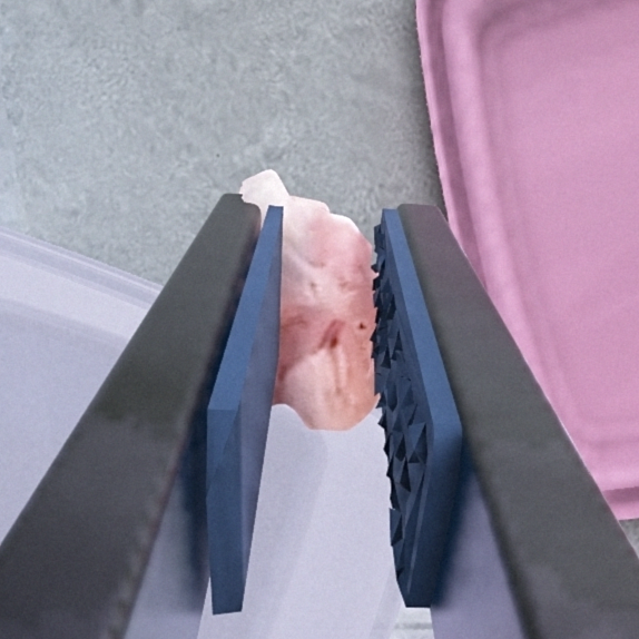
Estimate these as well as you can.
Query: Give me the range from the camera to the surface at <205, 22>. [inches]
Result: Roughly 7.8 inches.
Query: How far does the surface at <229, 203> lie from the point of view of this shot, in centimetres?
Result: Around 8.5 centimetres.
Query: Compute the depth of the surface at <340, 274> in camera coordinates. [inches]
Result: 3.4 inches, roughly.
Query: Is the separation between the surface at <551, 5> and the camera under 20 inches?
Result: yes
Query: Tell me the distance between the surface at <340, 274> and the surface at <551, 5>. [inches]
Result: 5.9 inches
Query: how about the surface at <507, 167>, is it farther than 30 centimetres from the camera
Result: no
